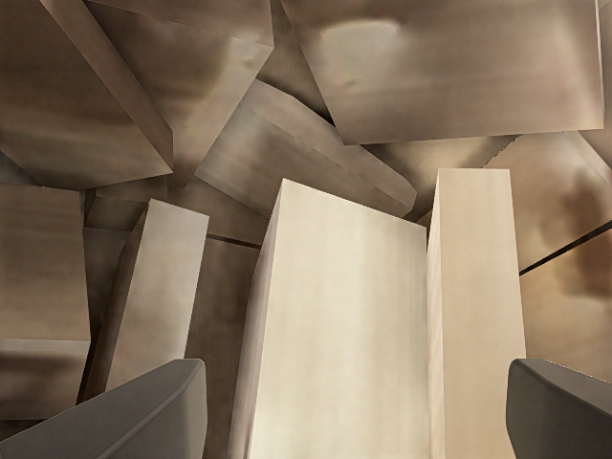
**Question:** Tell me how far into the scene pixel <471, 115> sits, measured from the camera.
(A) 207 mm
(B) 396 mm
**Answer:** (A)

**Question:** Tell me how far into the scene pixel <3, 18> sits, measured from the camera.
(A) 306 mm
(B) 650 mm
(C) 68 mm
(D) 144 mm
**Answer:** (D)

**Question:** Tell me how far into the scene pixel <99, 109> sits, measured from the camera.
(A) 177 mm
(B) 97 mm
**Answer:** (A)

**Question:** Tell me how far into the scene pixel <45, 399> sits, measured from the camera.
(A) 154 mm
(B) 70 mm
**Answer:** (A)

